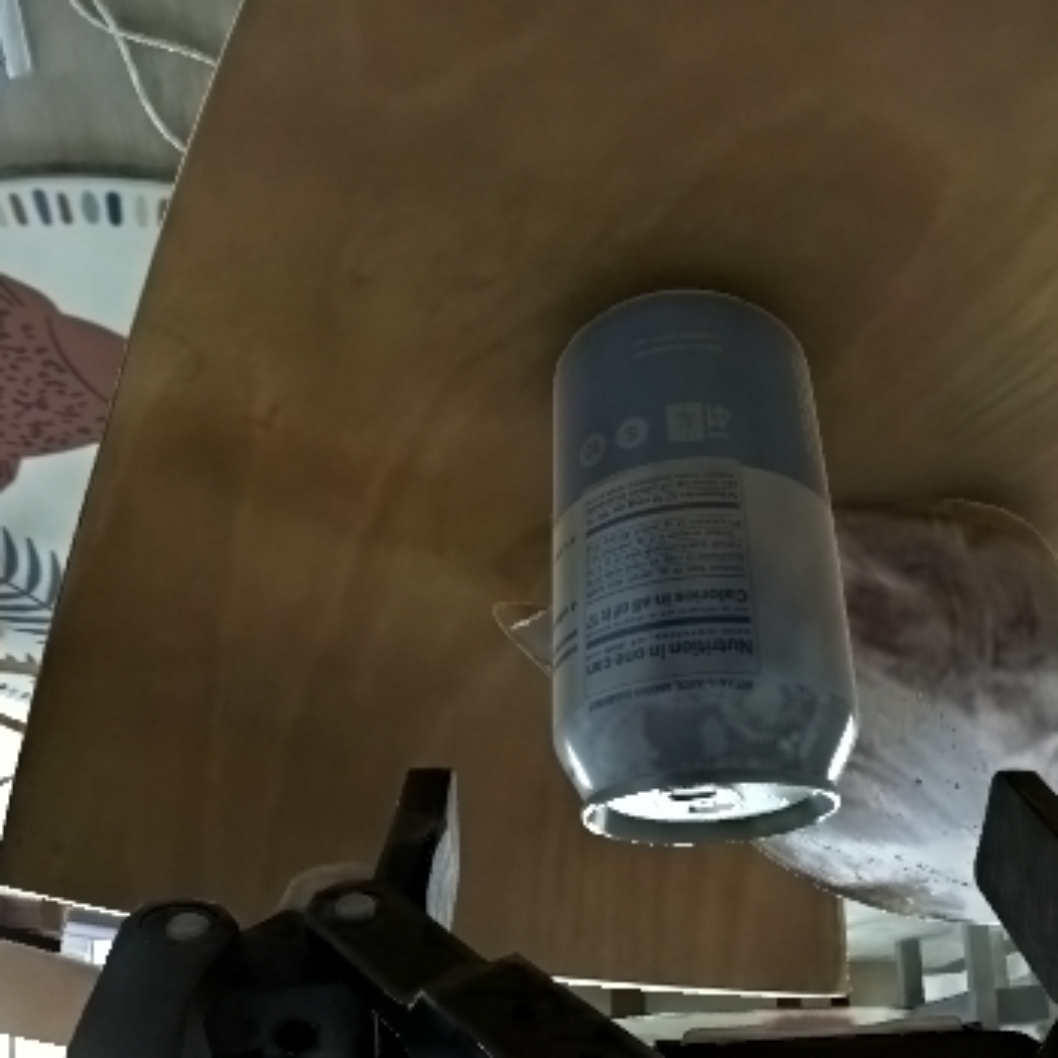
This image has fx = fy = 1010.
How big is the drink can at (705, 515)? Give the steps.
Actual span ≈ 12.9 cm
Edge pixels: (705, 290), (705, 843)
Span in pixels = 843 − 290 = 553 px
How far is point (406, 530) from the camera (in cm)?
33.3
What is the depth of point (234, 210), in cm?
20.3
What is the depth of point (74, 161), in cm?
81.0
